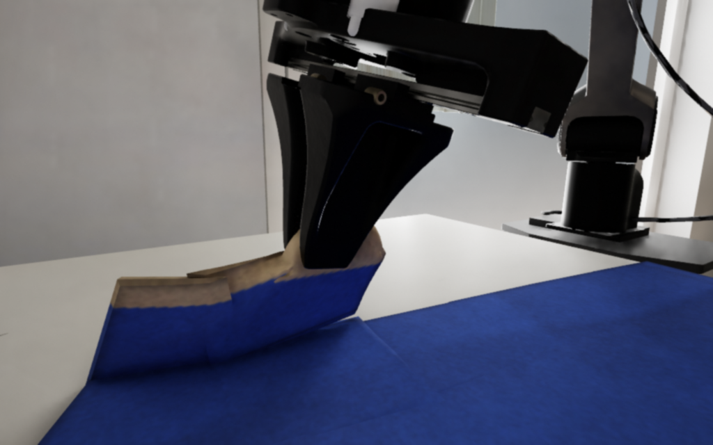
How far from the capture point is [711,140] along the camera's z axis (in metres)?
1.470

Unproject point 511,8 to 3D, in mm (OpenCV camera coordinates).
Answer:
(425, -587, 1067)

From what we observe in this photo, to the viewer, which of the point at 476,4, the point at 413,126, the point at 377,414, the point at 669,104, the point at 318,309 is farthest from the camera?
the point at 669,104

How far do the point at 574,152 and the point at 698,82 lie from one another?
146.3 centimetres

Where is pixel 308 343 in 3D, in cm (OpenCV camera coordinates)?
(-2.5, 6.1, 19.8)

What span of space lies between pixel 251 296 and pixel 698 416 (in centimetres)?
17.9

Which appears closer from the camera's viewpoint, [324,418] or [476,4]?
[324,418]

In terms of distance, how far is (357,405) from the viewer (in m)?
0.152

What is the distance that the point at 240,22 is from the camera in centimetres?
53.5

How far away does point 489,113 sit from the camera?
0.088 meters

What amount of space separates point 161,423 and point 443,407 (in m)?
0.106

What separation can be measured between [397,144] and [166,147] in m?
0.461

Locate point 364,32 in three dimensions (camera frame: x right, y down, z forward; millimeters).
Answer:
(2, -52, 106)

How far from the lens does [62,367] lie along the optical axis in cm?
18.8

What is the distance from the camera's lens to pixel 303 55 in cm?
17.7

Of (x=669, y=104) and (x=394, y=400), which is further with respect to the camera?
(x=669, y=104)

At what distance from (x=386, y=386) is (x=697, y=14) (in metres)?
1.967

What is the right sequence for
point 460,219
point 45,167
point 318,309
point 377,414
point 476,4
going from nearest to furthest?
point 377,414 < point 318,309 < point 45,167 < point 476,4 < point 460,219

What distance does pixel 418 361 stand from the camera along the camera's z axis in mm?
184

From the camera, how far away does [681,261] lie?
16.07 inches

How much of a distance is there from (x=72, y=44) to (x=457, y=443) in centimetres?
55.2

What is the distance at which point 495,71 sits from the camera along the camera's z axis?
8.7 centimetres

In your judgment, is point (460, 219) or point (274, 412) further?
point (460, 219)
